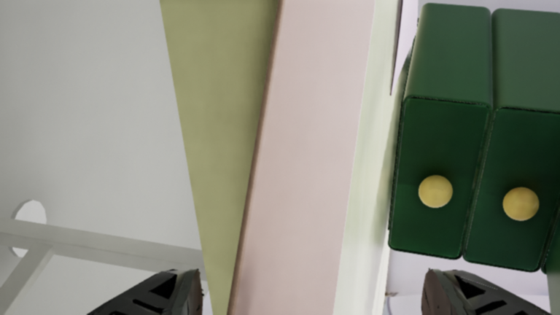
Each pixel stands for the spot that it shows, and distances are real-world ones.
What's the length of the vector from the point at (68, 262) to the point at (277, 20)?
Answer: 1.50 m
Which of the point at (68, 262) or the point at (277, 20) is the shorter distance from the camera?
Answer: the point at (277, 20)
what depth is the point at (62, 286) at
Answer: 1.46 m
Quick sanity check: the point at (487, 228) more than 1.1 m out from the camera? Answer yes or no.
Answer: no
What's the distance to the point at (506, 97) from the camera position?
Answer: 0.52 m
